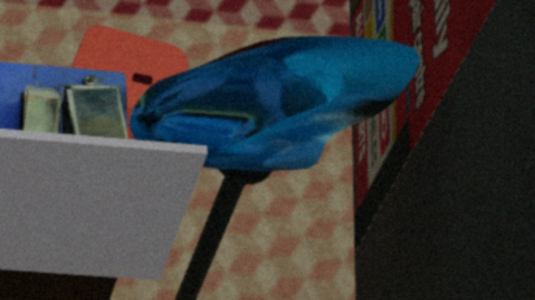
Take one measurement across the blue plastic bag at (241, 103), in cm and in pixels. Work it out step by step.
True span ≈ 51.1 cm
Edges: (136, 103), (391, 103)
Span in pixels = 391 - 136 = 255 px
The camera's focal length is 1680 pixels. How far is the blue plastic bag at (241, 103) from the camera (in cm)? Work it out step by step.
Depth = focal length · true span / span in pixels = 1680 · 51.1 / 255 = 336.7 cm
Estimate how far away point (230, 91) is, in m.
3.334
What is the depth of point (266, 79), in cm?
336.5
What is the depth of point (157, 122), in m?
3.225
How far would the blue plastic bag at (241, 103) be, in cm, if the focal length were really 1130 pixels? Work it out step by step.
Depth = focal length · true span / span in pixels = 1130 · 51.1 / 255 = 226.4 cm
